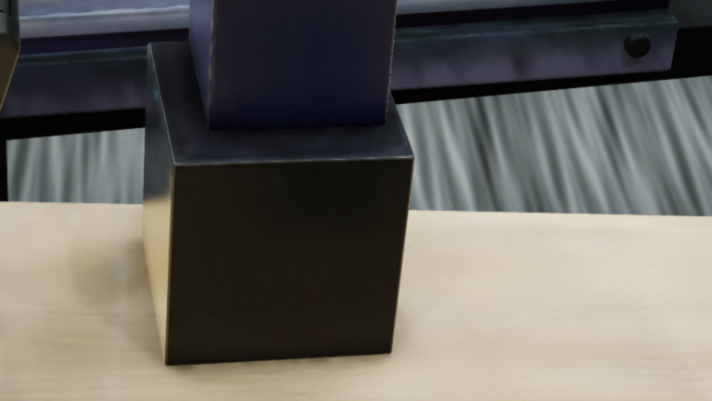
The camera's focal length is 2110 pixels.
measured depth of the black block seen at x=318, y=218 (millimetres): 574
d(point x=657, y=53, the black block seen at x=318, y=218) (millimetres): 271
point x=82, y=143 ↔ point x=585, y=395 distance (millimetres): 1971
